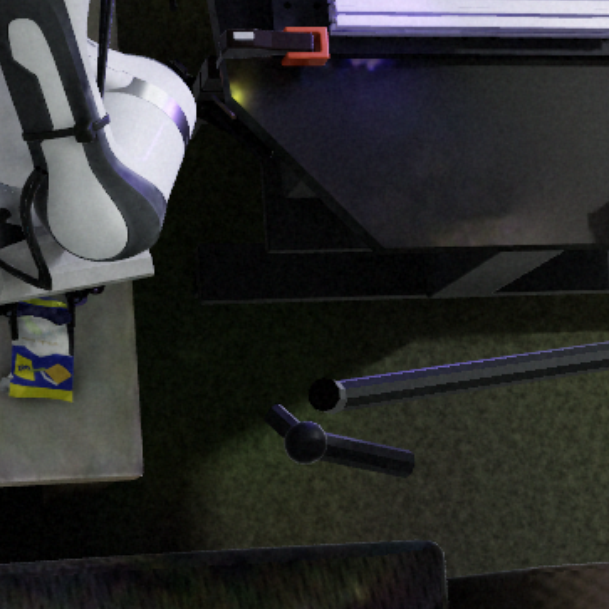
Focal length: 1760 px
Range to pixel (x=534, y=411)?
Answer: 2.27 m
Pixel (x=264, y=373) — depth?
Answer: 2.20 m
Guess how far pixel (x=247, y=359) is from the lens.
Answer: 2.20 m
What depth does the camera see pixel (x=356, y=302) at?
Answer: 2.24 m
Can you tell me which is farther away, pixel (x=385, y=218) or pixel (x=527, y=286)?
Answer: Pixel (x=527, y=286)
Find the depth of the blue yellow wrapper near (x=41, y=339).
Answer: 1.64 m
